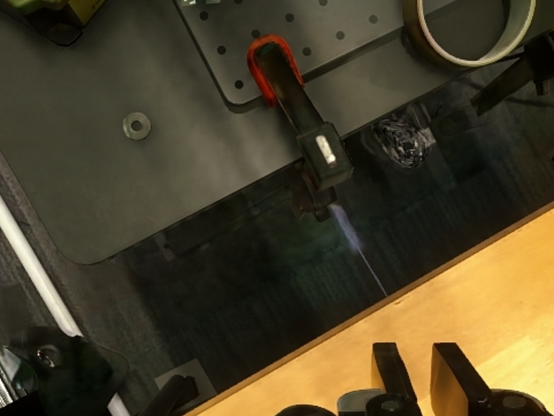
Okay so which is closer to the fingers, the spot at (492, 376) or the spot at (98, 232)? the spot at (492, 376)
How far is the wide hollow ring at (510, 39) from the end of the gripper fingers? In cm, please. Round it. about 29 cm
Current distance from fingertips to the washer? In cm, please. Round it. about 28 cm
